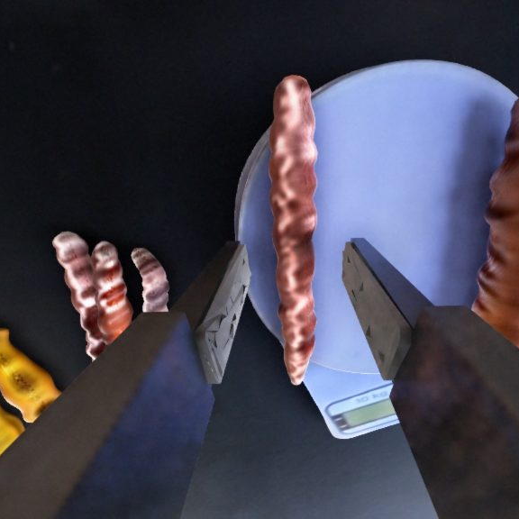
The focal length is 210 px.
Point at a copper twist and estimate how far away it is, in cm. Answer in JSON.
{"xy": [295, 123], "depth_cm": 6.5}
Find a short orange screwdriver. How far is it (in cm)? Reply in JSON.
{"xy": [19, 371], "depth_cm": 14.7}
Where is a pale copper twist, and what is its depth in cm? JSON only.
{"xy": [146, 259], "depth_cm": 12.8}
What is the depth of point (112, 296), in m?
0.130
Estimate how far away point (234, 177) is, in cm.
12.2
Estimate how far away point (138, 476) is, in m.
0.023
